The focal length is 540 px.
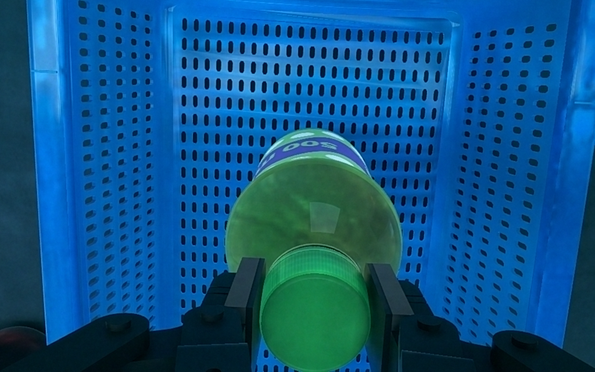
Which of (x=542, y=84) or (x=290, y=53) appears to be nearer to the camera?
(x=542, y=84)

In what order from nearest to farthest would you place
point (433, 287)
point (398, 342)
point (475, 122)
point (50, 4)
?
1. point (398, 342)
2. point (50, 4)
3. point (475, 122)
4. point (433, 287)

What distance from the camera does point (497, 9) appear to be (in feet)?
1.01

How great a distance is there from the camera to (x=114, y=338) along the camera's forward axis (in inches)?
4.07

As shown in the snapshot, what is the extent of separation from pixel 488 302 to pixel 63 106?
0.838 ft

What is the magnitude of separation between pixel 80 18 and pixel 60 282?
17.5cm

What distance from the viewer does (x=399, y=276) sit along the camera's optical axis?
1.238 ft

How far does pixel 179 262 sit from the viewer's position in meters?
0.38

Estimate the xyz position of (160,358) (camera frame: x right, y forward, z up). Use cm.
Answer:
(-2.7, 10.7, -3.4)

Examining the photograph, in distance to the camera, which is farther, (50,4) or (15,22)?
(15,22)

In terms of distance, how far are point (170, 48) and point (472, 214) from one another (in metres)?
0.22

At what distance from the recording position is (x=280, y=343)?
140mm

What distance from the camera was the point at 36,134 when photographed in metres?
0.26

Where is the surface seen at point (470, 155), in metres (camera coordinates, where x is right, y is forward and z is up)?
(0.108, 0.335, 0.019)

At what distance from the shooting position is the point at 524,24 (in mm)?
284

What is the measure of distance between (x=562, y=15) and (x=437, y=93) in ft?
0.35

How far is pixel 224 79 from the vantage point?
1.145ft
